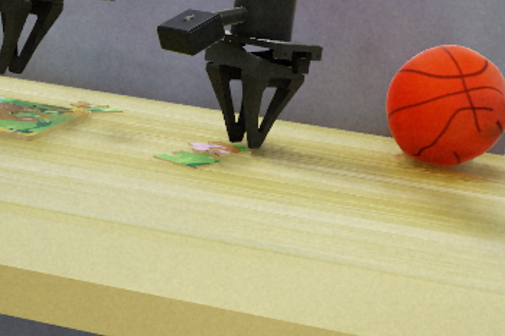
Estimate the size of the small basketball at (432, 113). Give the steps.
Physical size ≈ 11.5 cm
Edges: (391, 134), (503, 77)
Size in pixels = √((503 - 391)² + (134 - 77)²) = 126 px
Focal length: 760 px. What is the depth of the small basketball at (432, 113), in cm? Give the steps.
Distance = focal length · physical size / size in pixels = 760 · 11.5 / 126 = 69.4 cm
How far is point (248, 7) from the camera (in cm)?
67.3
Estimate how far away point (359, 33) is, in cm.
88.6
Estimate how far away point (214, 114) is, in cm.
89.0
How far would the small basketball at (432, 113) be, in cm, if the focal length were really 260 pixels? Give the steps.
Distance = focal length · physical size / size in pixels = 260 · 11.5 / 126 = 23.7 cm
